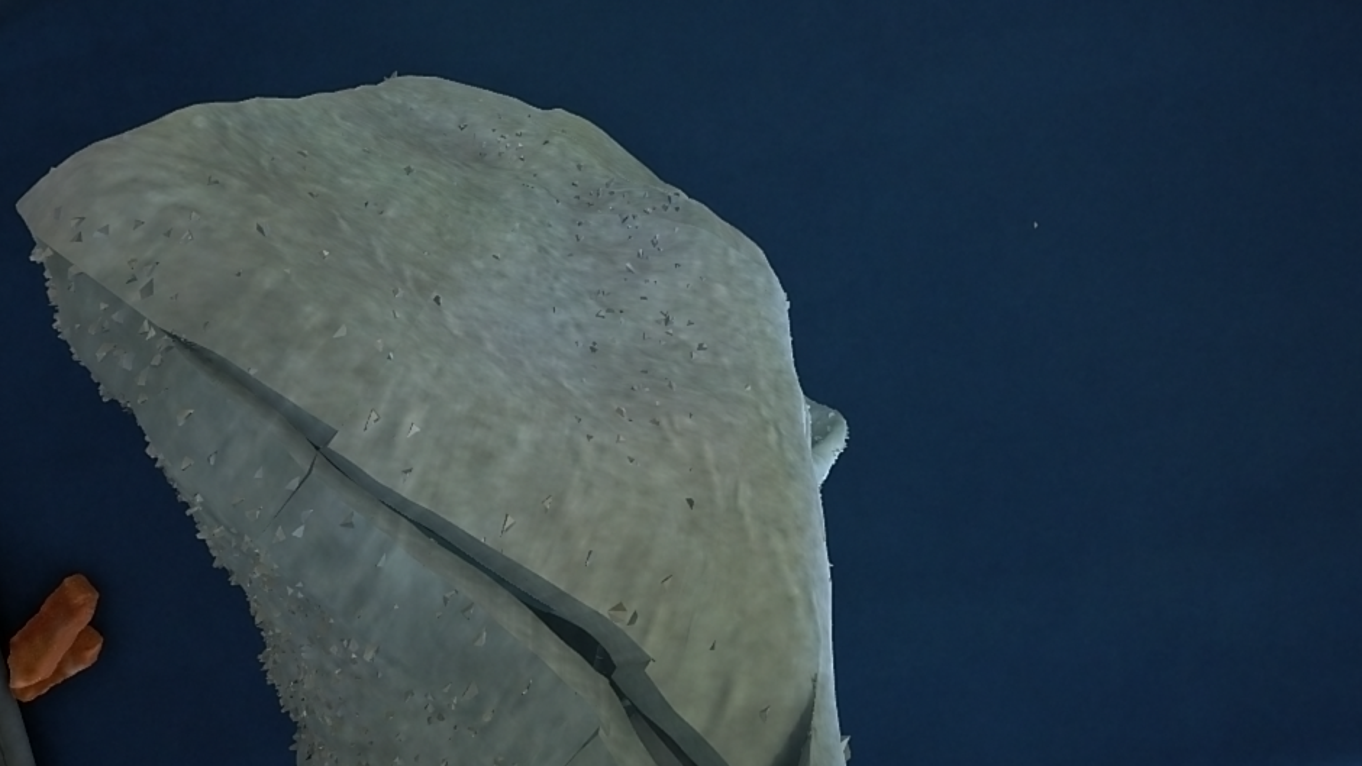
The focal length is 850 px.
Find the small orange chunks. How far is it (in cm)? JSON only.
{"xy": [48, 661], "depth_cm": 25.3}
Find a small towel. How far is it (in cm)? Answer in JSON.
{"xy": [542, 429], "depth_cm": 9.0}
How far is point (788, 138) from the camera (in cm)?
24.1
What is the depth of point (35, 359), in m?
0.251
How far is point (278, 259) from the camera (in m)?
0.088
